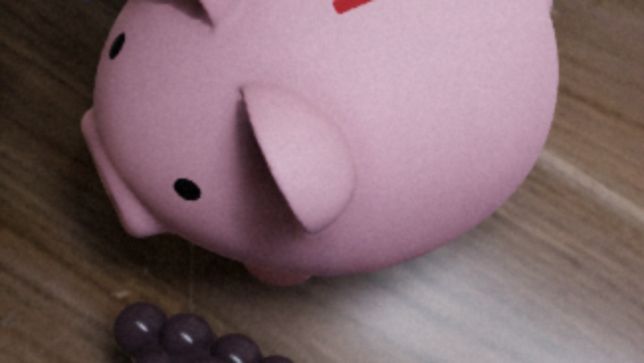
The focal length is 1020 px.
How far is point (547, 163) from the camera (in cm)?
37.7
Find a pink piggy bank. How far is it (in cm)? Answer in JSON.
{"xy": [220, 84], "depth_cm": 26.7}
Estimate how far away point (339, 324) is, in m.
0.359
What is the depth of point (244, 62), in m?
0.266
